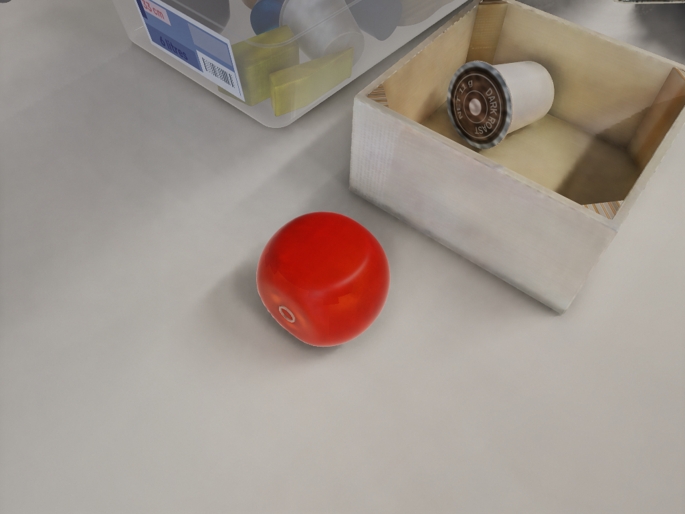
Using depth, how far is the coffee pod at pixel (483, 104) from the surface at (548, 342)?
1: 0.712 m
2: 0.409 m
3: 0.236 m
4: 0.136 m
4: 0.136 m

For this image, determine the depth of the coffee pod at pixel (483, 104).
1: 0.042 m
2: 0.312 m
3: 0.161 m
4: 0.083 m
2: 0.312 m

The surface at (267, 253) further away than the surface at (433, 71)?
1: Yes
2: No
2: No

Say the depth of the surface at (403, 477).
1: 0.427 m
2: 0.225 m
3: 0.118 m
2: 0.225 m

If I'm looking through this camera, how far away is the surface at (182, 239)?
1: 0.065 m
2: 0.295 m
3: 0.031 m
4: 0.139 m
2: 0.295 m

Quick one: depth of the surface at (548, 342)?
1: 0.263 m
2: 0.528 m
1: 0.263 m

Work out how far the surface at (182, 239) is from the surface at (175, 355).
1: 0.068 m
2: 0.139 m
1: 0.068 m

